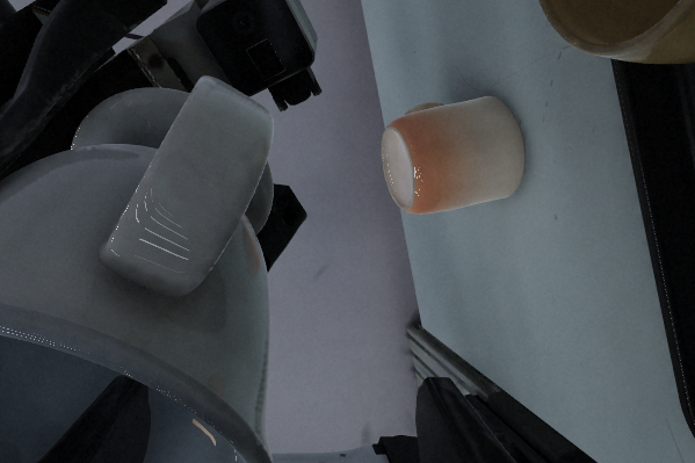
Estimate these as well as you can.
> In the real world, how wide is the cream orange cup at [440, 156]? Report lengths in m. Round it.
0.12 m
